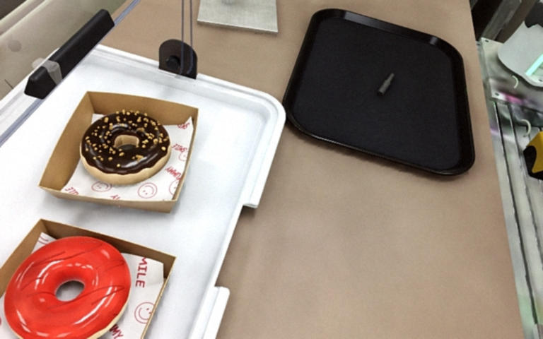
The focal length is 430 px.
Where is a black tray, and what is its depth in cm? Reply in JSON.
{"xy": [337, 94], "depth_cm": 62.7}
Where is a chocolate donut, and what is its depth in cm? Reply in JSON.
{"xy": [153, 142], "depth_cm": 45.8}
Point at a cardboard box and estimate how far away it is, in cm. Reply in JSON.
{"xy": [56, 168], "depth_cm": 43.4}
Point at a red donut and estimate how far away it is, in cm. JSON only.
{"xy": [112, 284], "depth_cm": 34.7}
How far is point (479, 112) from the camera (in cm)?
66.6
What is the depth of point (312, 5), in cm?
79.6
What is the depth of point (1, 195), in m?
0.425
